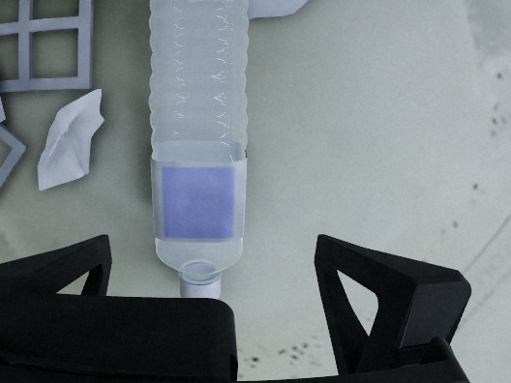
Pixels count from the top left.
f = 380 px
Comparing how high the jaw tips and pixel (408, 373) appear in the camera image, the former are higher.
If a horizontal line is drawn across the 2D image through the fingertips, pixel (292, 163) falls above it.
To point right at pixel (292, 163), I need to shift 0.05 meters right and 0.00 meters up.
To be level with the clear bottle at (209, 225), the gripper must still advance 0.04 meters.
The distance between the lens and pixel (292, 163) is 0.25 meters.
